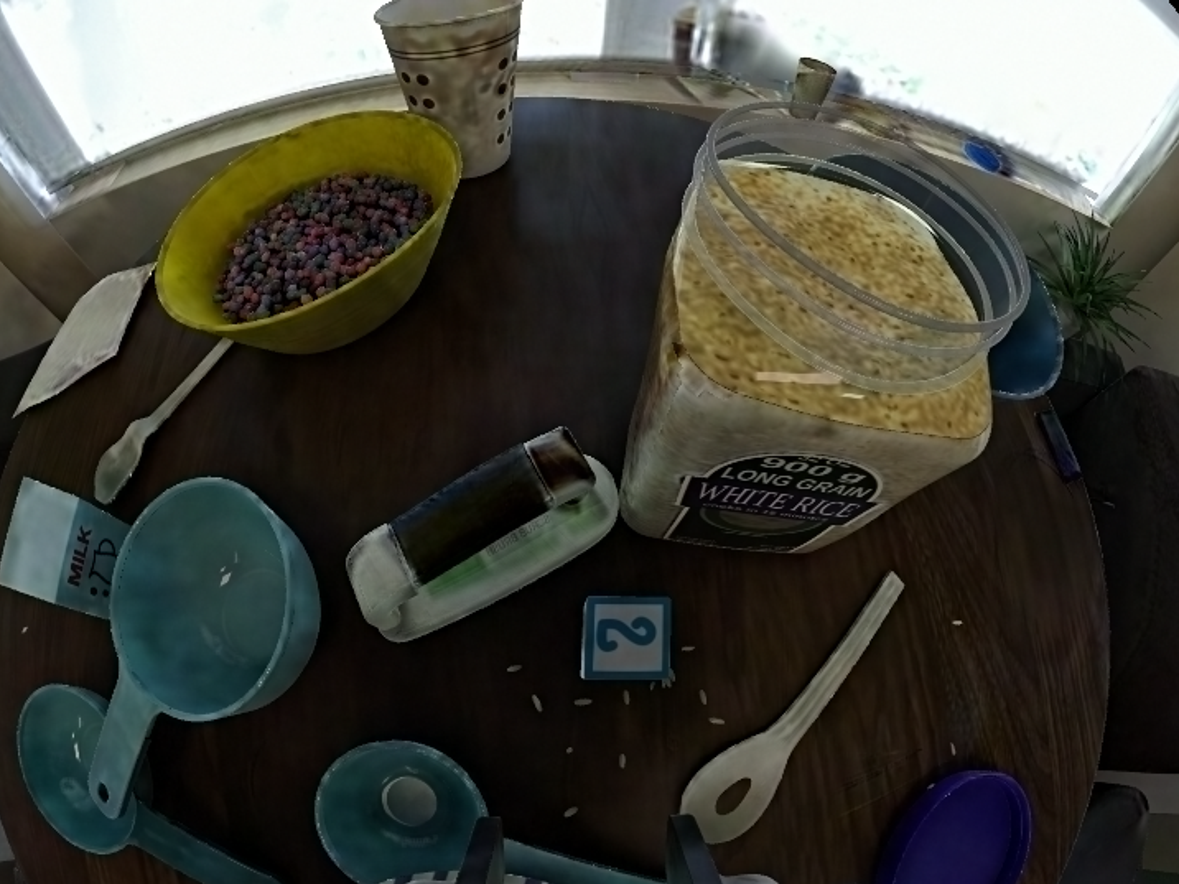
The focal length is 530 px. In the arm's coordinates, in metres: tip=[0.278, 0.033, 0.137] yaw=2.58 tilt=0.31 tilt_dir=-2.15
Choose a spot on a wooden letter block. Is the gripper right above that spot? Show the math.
Wooden letter block: at (636, 649)
Where the gripper would land: (578, 789)
Gap right in the picture ≈ 0.019 m
Gap up in the picture ≈ 0.056 m
Picture right, in the arm's axes = (cos(yaw), sin(yaw)) = (cos(2.58), sin(2.58)) = (-0.846, 0.533)
Picture up, in the arm's axes = (-sin(yaw), cos(yaw)) = (-0.533, -0.846)
Move = gap right * picture right + gap up * picture up = 0.019 * (-0.846, 0.533) + 0.056 * (-0.533, -0.846) = (-0.046, -0.037) m
Goal = tip + move = (0.278, 0.033) + (-0.046, -0.037) = (0.232, -0.004) m
Length of the move = sqrt((-0.046)^2 + (-0.037)^2) = 0.059 m
Lined up (within 0.02 m)? 0.059 >= 0.02, so no
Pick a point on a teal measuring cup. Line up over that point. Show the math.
Teal measuring cup: at (56, 725)
Where the gripper would land: (578, 789)
Gap right in the picture ≈ -0.261 m
Gap up in the picture ≈ -0.014 m (measured parallel to the ground, though from here the point appears above the landing spot)
Picture right, in the arm's axes = (cos(yaw), sin(yaw)) = (cos(2.58), sin(2.58)) = (-0.846, 0.533)
Picture up, in the arm's axes = (-sin(yaw), cos(yaw)) = (-0.533, -0.846)
Move = gap right * picture right + gap up * picture up = -0.261 * (-0.846, 0.533) + (-0.014) * (-0.533, -0.846) = (0.228, -0.127) m
Goal = tip + move = (0.278, 0.033) + (0.228, -0.127) = (0.506, -0.094) m
Length of the move = sqrt(0.228^2 + (-0.127)^2) = 0.261 m
Lined up already (within 0.02 m)? 0.261 >= 0.02, so no
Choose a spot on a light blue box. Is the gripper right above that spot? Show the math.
Light blue box: at (73, 572)
Where the gripper would land: (578, 789)
Gap right in the picture ≈ -0.230 m
Gap up in the picture ≈ 0.065 m
Picture right, in the arm's axes = (cos(yaw), sin(yaw)) = (cos(2.58), sin(2.58)) = (-0.846, 0.533)
Picture up, in the arm's axes = (-sin(yaw), cos(yaw)) = (-0.533, -0.846)
Move = gap right * picture right + gap up * picture up = -0.230 * (-0.846, 0.533) + 0.065 * (-0.533, -0.846) = (0.160, -0.178) m
Goal = tip + move = (0.278, 0.033) + (0.160, -0.178) = (0.438, -0.145) m
Length of the move = sqrt(0.160^2 + (-0.178)^2) = 0.239 m
Lined up (within 0.02 m)? 0.239 >= 0.02, so no
